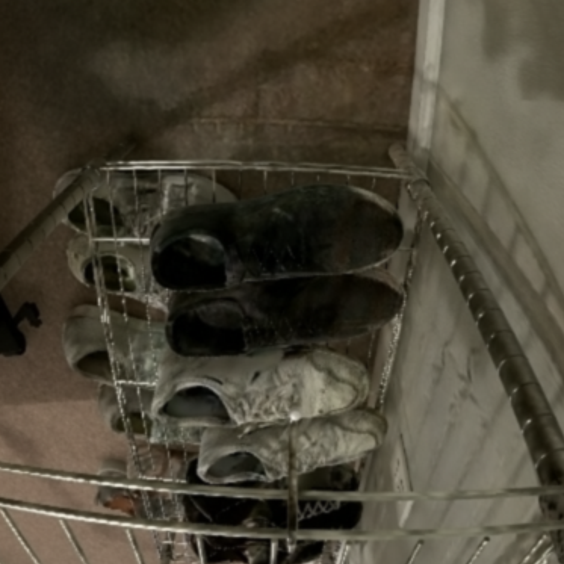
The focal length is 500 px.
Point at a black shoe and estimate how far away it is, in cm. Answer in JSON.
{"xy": [301, 224], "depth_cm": 50.3}
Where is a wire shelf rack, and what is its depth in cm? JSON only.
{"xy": [561, 492], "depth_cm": 19.9}
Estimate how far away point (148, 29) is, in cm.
55.7
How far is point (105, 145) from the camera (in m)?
0.658
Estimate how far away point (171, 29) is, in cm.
55.8
